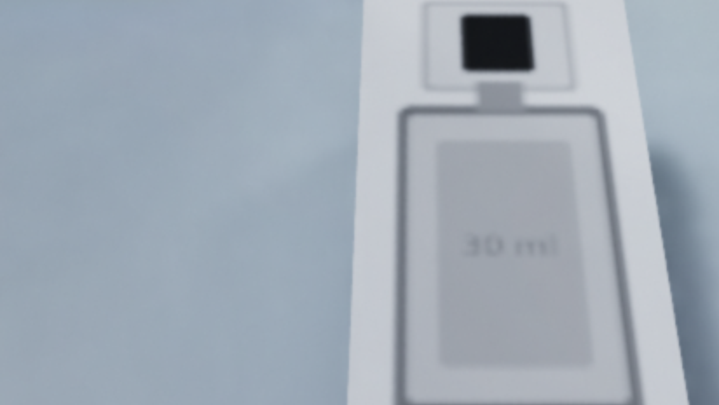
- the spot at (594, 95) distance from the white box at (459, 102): 0.020 meters.
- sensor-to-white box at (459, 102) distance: 0.184 meters.
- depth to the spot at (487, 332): 0.158 meters.
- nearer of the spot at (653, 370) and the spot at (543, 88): The spot at (653, 370).
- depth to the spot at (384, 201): 0.172 meters.
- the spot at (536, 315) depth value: 0.159 meters.
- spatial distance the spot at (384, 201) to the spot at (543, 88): 0.032 meters.
